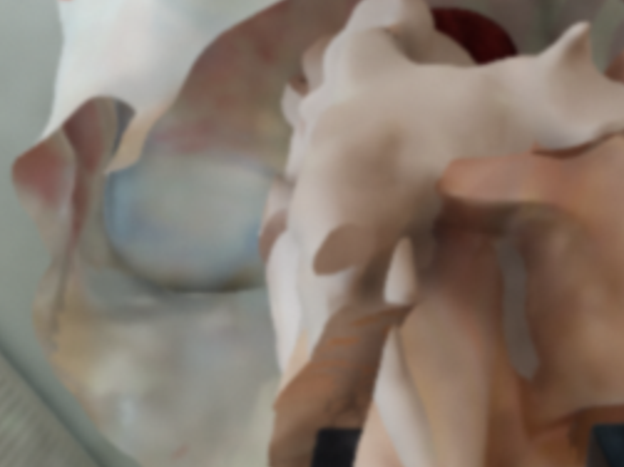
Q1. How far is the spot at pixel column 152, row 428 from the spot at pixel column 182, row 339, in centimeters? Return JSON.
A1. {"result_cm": 4.4}

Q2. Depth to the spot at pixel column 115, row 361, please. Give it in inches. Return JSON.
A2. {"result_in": 11.1}

